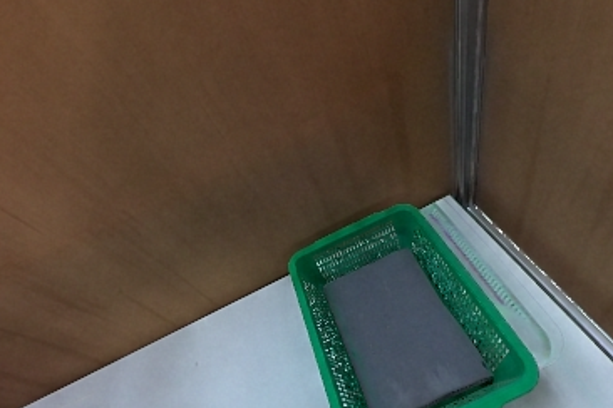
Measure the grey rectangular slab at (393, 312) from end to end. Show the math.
Real size ≈ 25.1 cm
Edge pixels: (370, 262), (436, 404)
Size in the image = √((436 - 370)² + (404 - 262)²) = 157 px
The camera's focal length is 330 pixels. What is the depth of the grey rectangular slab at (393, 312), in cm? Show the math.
Depth = focal length × real size / size in the image = 330 × 25.1 / 157 = 52.8 cm
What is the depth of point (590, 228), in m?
0.460
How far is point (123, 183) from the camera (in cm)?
47.3
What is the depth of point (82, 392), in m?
0.720
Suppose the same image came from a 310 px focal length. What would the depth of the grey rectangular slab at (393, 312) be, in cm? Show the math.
Depth = focal length × real size / size in the image = 310 × 25.1 / 157 = 49.6 cm
